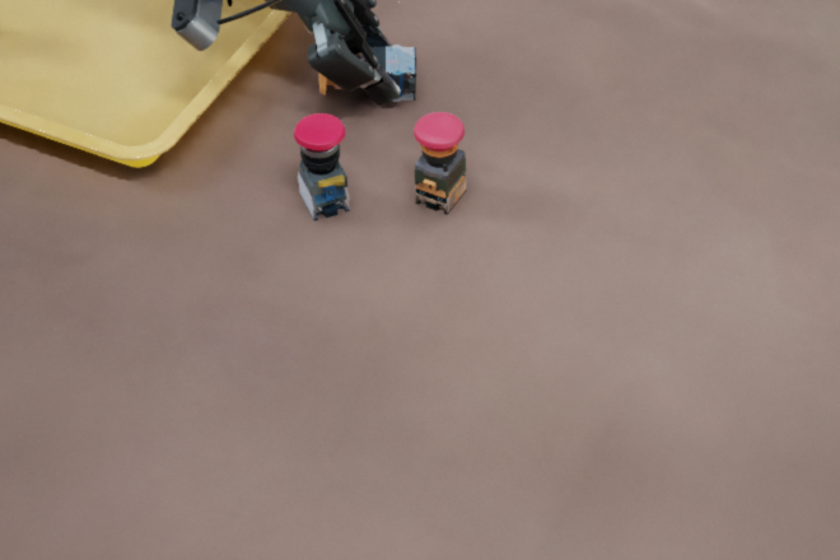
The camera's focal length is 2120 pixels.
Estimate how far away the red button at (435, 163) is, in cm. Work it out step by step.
Real size ≈ 4.0 cm
Edge pixels: (415, 164), (465, 163)
Size in the image = √((465 − 415)² + (164 − 163)²) = 50 px
Distance = focal length × real size ÷ size in the image = 2120 × 4.0 ÷ 50 = 169.6 cm
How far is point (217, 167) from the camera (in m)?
1.679
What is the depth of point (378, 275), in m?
1.596
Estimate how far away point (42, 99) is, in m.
1.727
